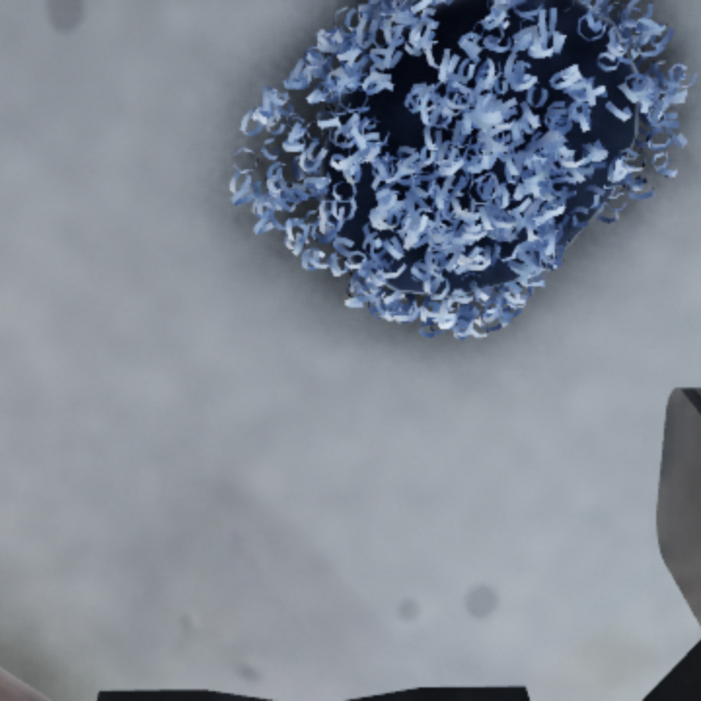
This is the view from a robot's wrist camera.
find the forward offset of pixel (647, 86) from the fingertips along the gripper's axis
About 0.071 m.
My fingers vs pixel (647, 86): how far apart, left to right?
0.058 m to the right.
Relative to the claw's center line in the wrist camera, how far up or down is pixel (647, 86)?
0.034 m up.
